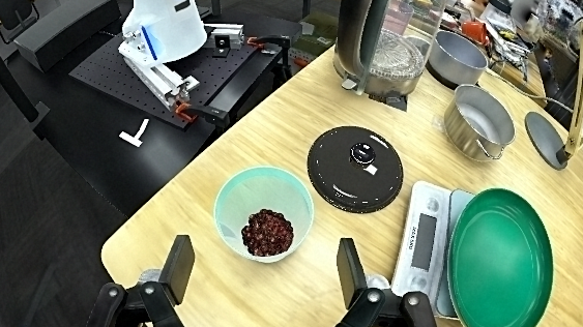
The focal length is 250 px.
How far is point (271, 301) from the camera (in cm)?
20.6
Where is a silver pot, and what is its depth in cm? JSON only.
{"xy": [489, 132], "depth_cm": 31.9}
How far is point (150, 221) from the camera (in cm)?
25.2
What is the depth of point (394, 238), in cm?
24.0
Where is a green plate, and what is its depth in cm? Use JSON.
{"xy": [503, 260], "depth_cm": 18.2}
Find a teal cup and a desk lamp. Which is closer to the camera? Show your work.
Teal cup: pixel (236, 202), depth: about 21.8 cm
Desk lamp: pixel (538, 127), depth: about 32.1 cm
Compare the depths: 21.8 < 32.1
Closer to the camera: teal cup
